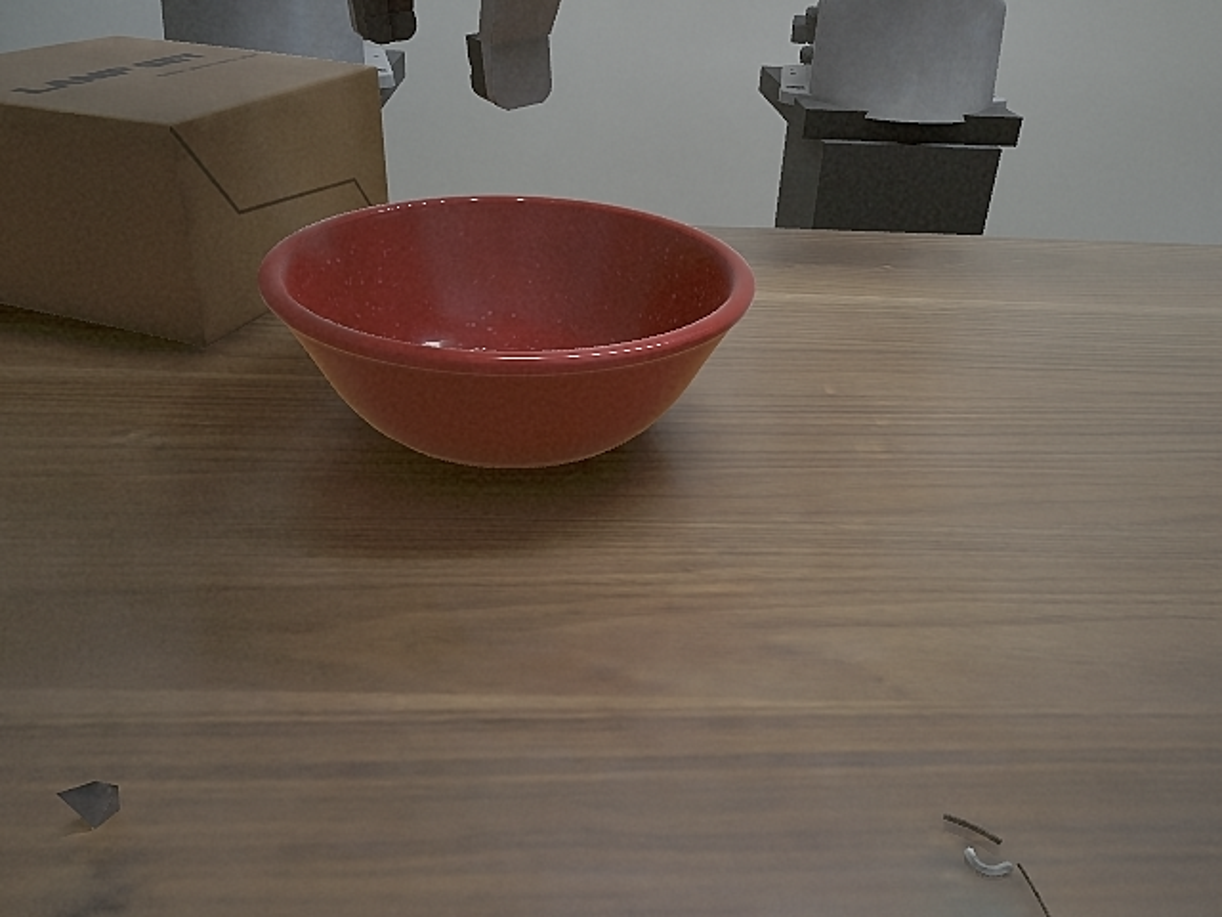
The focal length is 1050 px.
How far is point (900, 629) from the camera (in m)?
0.28
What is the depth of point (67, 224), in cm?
40.2
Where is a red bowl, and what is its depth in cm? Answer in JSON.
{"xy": [470, 302], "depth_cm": 41.8}
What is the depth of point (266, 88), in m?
0.43
